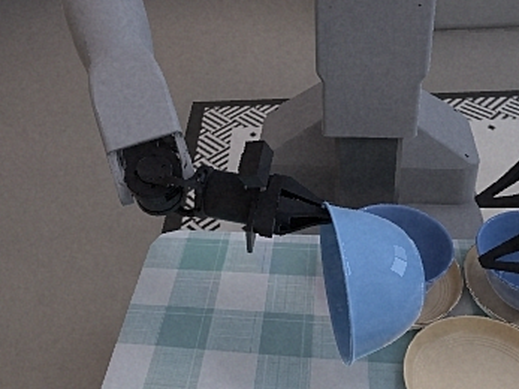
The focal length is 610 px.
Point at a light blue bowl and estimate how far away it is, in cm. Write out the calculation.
Position in the image: (368, 268)
Edge pixels: (363, 210), (385, 346)
Span in pixels = sqrt((385 - 363)^2 + (346 - 210)^2) = 138 px
Actual span ≈ 13.5 cm
Distance = focal length * actual span / span in pixels = 610 * 13.5 / 138 = 59.7 cm
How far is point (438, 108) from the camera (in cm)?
140.5
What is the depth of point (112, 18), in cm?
76.2
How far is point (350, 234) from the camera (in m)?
0.603
